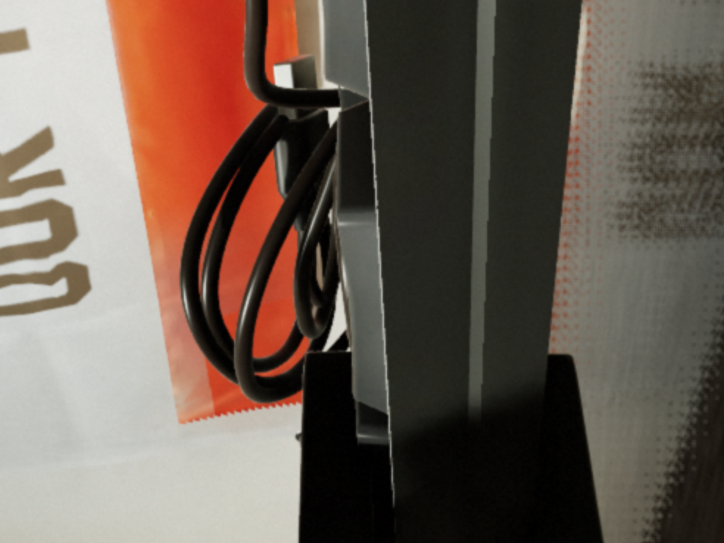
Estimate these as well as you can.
- Give me the range from the camera to the spot at pixel (109, 359). Reply in plain English.
- Its depth is about 918 millimetres.
- Give me the range from the camera to the spot at pixel (465, 193). Reply in plain English.
- Its depth is about 79 millimetres.
- Give me the range from the camera to the spot at pixel (171, 169). Reply in plain English.
- Its depth is about 826 millimetres.
